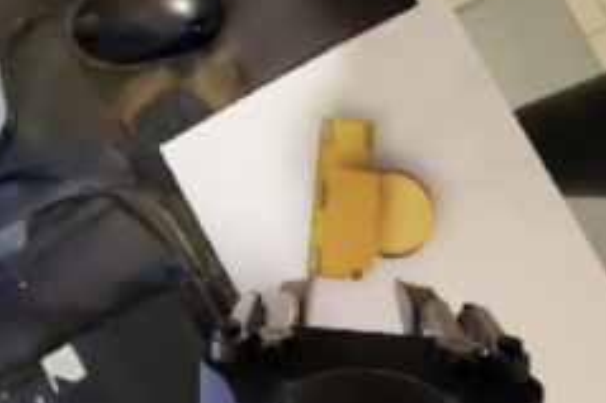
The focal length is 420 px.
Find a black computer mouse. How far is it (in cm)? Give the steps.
Location: (181, 6)
Edge pixels: (71, 31), (225, 5)
Apparent span = √((225 − 71)² + (31 − 5)²) = 156 px
Physical span ≈ 9.9 cm
Distance = focal length × physical span / apparent span = 420 × 9.9 / 156 = 26.7 cm
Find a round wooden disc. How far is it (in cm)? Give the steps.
Location: (404, 216)
Edge pixels: (405, 172), (405, 255)
Apparent span = 255 − 172 = 83 px
Physical span ≈ 5.2 cm
Distance = focal length × physical span / apparent span = 420 × 5.2 / 83 = 26.3 cm
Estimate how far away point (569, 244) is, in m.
0.268
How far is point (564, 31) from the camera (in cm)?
79.8
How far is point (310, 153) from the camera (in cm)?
27.7
